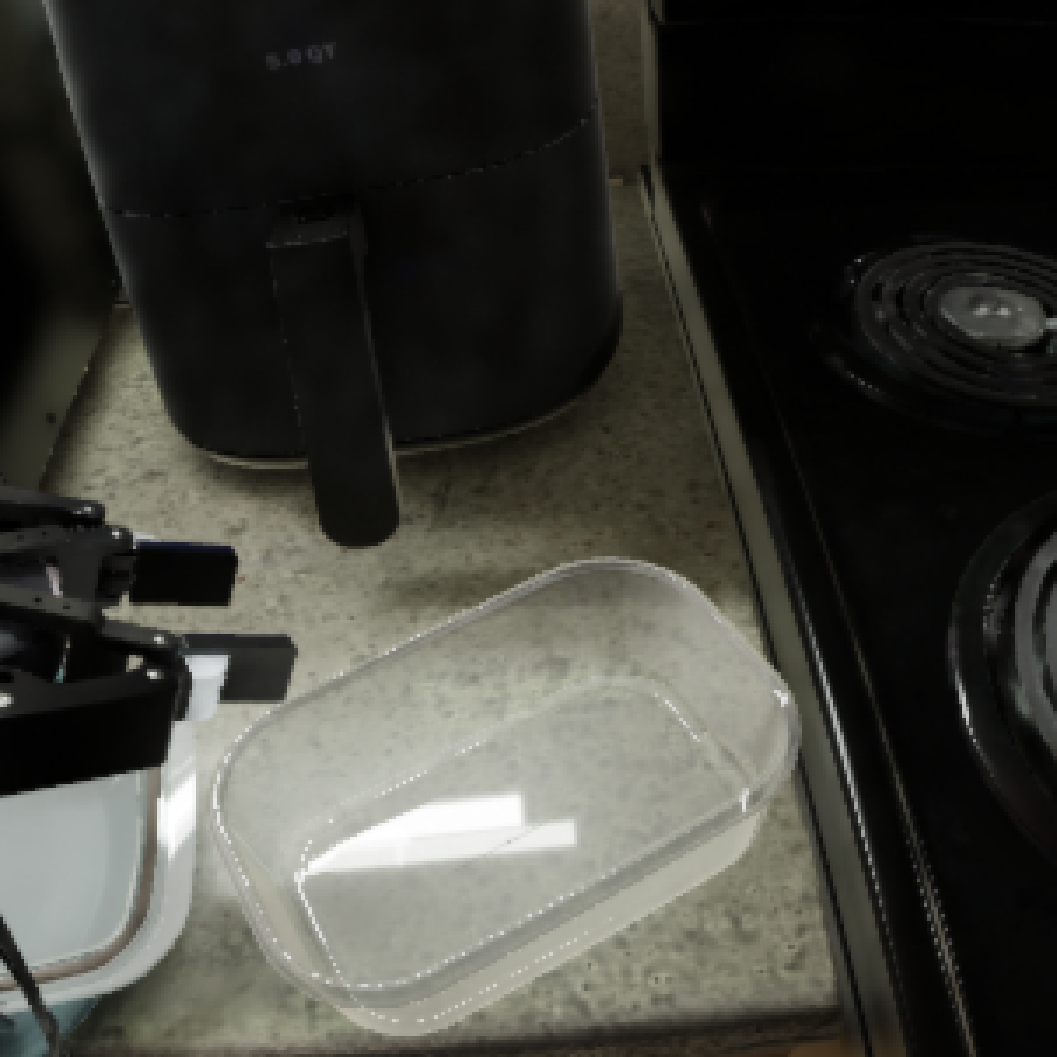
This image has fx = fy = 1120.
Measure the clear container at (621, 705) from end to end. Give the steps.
True span ≈ 20.4 cm
Opposite edges: (248, 921), (767, 661)
Span in the image = √((767 - 248)² + (921 - 661)²) = 580 px
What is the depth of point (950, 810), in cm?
36.1
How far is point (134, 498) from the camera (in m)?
0.573
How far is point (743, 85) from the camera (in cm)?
58.8
